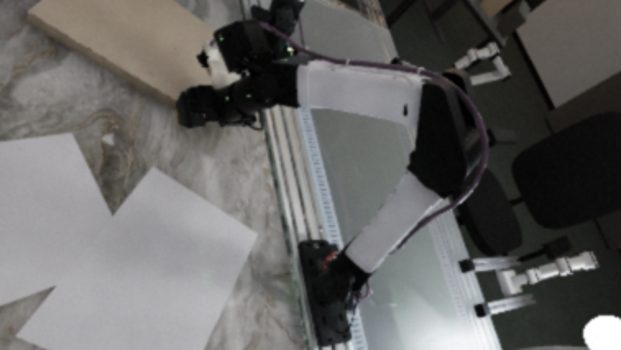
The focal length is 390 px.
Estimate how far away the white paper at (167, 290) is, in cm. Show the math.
Actual size ≈ 20.9 cm
Opposite edges: (84, 251), (219, 315)
Size in pixels = √((219 - 84)² + (315 - 251)²) = 149 px
Depth = focal length · actual size / size in pixels = 390 · 20.9 / 149 = 54.7 cm
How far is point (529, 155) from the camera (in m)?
2.028
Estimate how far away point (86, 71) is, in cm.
63.0
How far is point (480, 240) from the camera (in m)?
1.819
